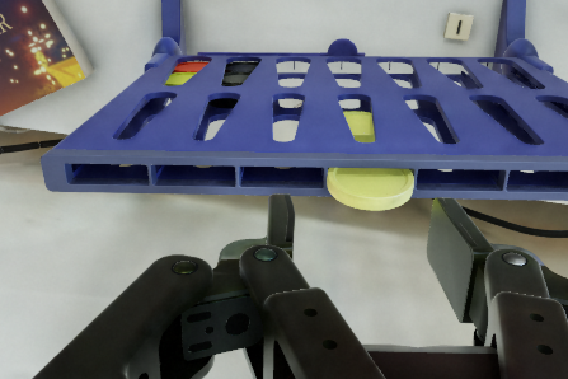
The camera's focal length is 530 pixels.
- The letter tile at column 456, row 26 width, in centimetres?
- About 2.0 centimeters
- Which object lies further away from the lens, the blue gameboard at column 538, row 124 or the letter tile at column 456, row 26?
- The letter tile
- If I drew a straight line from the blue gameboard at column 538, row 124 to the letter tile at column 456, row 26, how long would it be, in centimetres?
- About 19.5 centimeters
